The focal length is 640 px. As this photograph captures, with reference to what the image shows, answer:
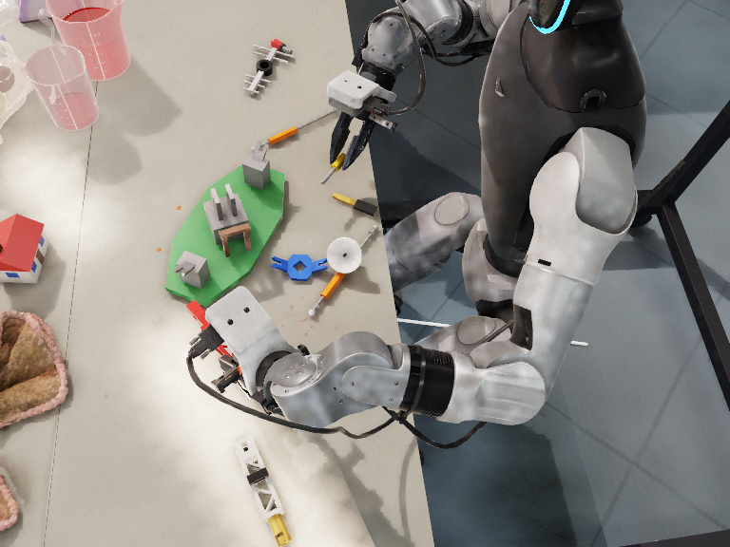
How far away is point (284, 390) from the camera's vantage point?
0.56m

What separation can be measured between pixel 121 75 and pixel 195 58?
11.7 cm

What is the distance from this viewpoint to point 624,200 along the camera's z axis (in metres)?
0.57

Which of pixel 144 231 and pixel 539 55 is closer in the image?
pixel 539 55

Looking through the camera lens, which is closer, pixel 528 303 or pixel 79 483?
pixel 528 303

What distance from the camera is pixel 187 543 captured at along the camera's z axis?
0.67 m

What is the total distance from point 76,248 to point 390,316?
16.38 inches

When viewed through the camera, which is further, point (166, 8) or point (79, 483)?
point (166, 8)

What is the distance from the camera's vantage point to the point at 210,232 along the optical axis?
849mm

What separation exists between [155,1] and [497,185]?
0.72 metres

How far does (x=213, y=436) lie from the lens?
0.73 meters

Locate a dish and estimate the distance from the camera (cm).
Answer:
[347,248], 82.8 cm

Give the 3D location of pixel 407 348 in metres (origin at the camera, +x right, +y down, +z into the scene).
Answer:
(0.038, 0.067, 0.573)

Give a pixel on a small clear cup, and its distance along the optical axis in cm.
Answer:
(50, 64), 89.7 cm

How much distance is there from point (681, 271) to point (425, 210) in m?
0.98

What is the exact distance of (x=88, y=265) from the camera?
82.1 centimetres

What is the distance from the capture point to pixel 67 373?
74.8cm

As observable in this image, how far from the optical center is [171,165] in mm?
912

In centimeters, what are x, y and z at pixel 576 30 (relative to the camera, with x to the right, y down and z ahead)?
(19.0, -21.8, 57.7)
